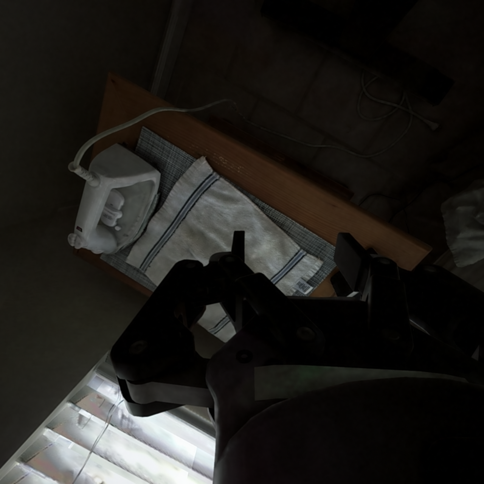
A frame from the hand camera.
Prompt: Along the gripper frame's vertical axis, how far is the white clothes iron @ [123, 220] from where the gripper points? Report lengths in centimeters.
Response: Down 9.4 cm.

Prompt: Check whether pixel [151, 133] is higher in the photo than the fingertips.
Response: Yes.

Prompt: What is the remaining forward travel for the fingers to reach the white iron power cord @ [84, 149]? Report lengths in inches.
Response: About 7.1 in.

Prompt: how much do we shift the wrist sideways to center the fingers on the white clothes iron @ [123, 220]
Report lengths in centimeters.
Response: Left 27.0 cm.

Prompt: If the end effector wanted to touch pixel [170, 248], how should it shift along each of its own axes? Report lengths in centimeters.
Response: Left 19.2 cm, then down 16.5 cm, then forward 30.9 cm.

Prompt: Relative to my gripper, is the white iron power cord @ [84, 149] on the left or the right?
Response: Left.

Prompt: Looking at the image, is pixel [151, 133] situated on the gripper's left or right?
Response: Left.

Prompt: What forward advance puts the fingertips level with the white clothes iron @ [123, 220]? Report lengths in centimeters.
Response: About 28.9 cm.

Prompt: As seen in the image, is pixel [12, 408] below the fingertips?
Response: Yes.

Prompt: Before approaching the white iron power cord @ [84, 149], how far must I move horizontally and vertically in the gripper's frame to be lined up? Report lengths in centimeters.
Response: Left 24.2 cm, then up 4.5 cm.

